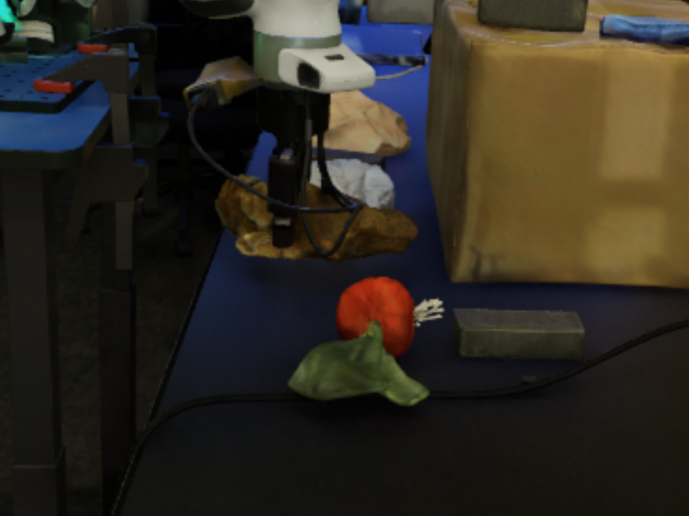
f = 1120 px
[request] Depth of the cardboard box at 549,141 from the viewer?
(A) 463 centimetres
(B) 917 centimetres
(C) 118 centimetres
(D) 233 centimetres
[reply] (C)
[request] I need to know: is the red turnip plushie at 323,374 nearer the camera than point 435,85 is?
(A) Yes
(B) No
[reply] (A)
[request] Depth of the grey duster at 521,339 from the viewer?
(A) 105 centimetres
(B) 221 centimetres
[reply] (A)
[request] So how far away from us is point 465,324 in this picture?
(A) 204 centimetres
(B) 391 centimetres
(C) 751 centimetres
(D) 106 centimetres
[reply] (D)
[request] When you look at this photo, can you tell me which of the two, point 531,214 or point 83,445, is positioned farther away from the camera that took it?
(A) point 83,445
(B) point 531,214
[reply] (A)
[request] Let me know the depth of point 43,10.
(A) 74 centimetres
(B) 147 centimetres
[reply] (B)
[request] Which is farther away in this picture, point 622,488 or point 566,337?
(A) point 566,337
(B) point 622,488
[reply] (A)
